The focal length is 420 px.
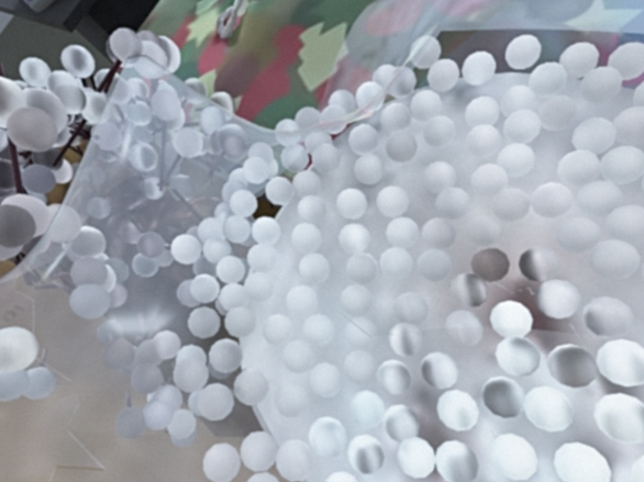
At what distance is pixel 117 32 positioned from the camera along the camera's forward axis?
151 mm

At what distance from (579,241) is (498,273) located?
0.026 metres

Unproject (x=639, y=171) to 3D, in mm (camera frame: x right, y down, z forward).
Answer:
(103, -23, 154)

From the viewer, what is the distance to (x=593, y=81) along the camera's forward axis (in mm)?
167

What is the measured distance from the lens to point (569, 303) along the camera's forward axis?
0.467ft

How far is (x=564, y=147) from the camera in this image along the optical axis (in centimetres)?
17.4

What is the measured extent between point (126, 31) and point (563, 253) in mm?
179

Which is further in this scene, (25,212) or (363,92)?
(363,92)

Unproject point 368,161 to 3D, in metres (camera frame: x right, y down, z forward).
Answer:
(0.018, -0.032, 0.176)

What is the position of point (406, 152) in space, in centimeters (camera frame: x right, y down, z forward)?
(3.2, -3.6, 17.6)

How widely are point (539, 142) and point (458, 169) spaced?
0.030 m

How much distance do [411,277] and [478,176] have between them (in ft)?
0.151

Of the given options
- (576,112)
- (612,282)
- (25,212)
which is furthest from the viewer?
(576,112)

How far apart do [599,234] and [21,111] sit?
0.184 metres

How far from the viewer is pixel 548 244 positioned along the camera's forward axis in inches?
6.44

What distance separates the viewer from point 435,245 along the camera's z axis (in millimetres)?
169

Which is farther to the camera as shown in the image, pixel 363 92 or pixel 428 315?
pixel 363 92

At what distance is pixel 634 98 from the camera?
0.165m

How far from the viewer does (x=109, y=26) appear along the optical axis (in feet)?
1.651

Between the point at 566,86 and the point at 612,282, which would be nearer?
the point at 612,282

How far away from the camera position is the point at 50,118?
11.8 centimetres

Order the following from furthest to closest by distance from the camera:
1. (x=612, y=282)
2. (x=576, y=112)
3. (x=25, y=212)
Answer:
(x=576, y=112) > (x=612, y=282) > (x=25, y=212)

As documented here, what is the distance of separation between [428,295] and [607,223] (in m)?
0.062
